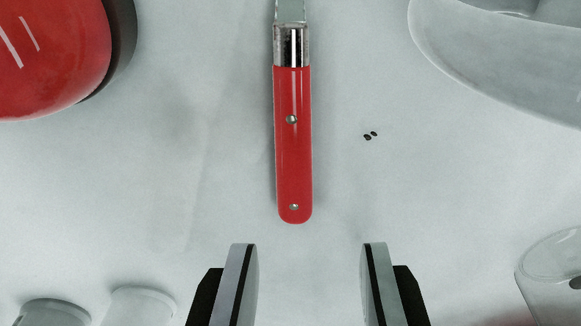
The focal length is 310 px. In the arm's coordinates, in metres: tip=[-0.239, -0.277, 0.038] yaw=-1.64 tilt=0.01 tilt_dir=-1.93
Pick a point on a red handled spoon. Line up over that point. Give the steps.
Red handled spoon: pixel (295, 169)
Spot straight below the gripper: (308, 165)
Gap right in the picture ~ -0.005 m
Gap up in the picture ~ 0.000 m
Picture right, in the arm's axes = (cos(yaw), sin(yaw)) = (cos(-1.64), sin(-1.64)) = (-0.069, -0.998)
Picture up, in the arm's axes = (-sin(yaw), cos(yaw)) = (0.998, -0.069)
Move = gap right * picture right + gap up * picture up = -0.005 * (-0.069, -0.998) + 0.000 * (0.998, -0.069) = (0.000, 0.005) m
Goal = tip + move = (-0.239, -0.277) + (0.000, 0.005) = (-0.239, -0.272) m
Length of the move = sqrt(0.000**2 + 0.005**2) = 0.005 m
Lined up before moving (within 0.02 m)? 0.005 < 0.02, so yes
